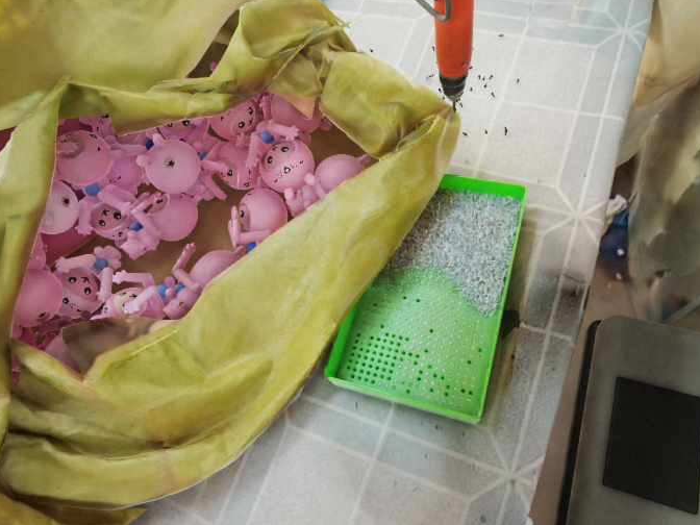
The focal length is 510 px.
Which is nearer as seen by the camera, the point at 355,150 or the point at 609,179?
the point at 609,179

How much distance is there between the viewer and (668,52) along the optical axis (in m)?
0.70

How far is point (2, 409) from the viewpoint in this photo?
15.52 inches

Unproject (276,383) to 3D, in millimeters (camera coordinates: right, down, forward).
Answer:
(-69, 113, 482)

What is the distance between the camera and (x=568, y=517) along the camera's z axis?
91.7cm

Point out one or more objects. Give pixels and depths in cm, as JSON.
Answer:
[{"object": "toy", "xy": [279, 168], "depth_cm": 53.7}, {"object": "green tray", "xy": [451, 353], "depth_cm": 49.5}]

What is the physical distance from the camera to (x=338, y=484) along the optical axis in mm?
475

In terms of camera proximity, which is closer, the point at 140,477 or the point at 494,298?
the point at 140,477

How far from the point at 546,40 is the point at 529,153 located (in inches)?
6.98

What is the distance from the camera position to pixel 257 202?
54.9 cm

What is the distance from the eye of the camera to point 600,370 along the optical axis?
982 millimetres

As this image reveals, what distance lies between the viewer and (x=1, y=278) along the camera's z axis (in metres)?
0.41

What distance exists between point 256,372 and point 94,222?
0.27 metres

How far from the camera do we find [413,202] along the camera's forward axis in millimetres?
503

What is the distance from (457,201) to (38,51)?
40.3cm

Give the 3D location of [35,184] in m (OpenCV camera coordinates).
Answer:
(-0.247, -0.061, 0.409)

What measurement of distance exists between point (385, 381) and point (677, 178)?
0.67 metres

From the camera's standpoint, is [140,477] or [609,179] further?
[609,179]
